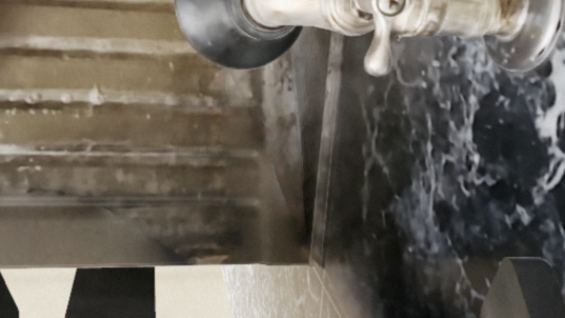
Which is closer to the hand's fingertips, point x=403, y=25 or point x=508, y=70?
Point x=403, y=25.
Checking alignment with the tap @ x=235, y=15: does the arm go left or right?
Left.
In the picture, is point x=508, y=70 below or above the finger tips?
Above.
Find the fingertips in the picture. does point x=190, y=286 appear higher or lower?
Lower.
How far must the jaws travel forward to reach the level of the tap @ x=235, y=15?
172 millimetres.
